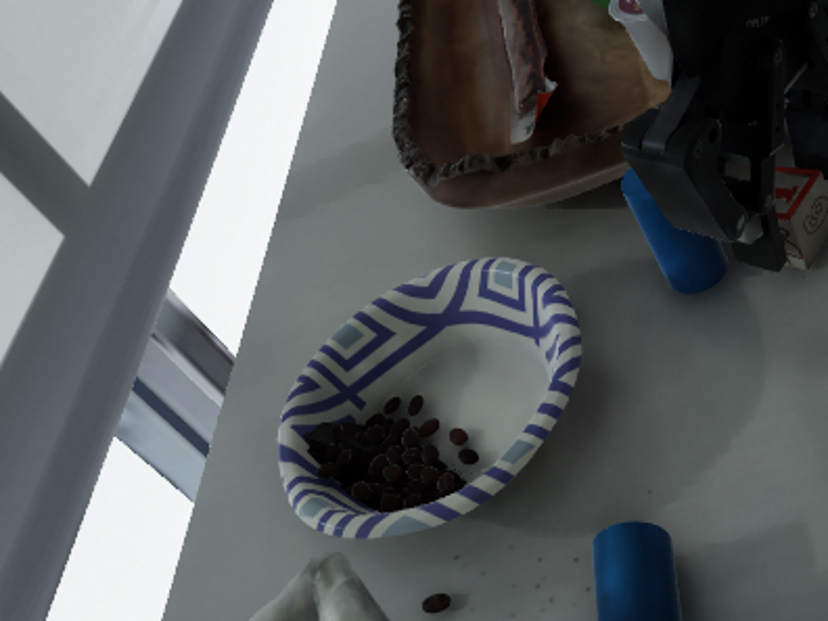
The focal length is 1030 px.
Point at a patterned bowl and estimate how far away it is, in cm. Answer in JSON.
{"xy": [502, 329], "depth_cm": 48.8}
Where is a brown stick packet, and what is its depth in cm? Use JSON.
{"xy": [530, 103], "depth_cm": 57.0}
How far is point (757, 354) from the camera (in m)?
0.42
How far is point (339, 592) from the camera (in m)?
0.31
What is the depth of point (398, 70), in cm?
62.1
